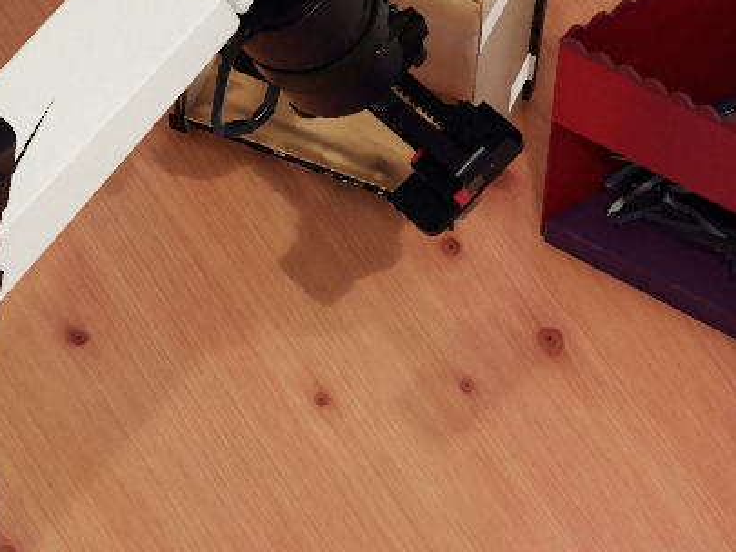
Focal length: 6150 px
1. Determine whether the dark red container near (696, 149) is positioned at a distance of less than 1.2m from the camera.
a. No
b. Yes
a
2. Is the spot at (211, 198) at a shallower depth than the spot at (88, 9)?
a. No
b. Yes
a
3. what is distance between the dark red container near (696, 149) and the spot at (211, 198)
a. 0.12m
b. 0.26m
b
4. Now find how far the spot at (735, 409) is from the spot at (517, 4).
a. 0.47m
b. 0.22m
b
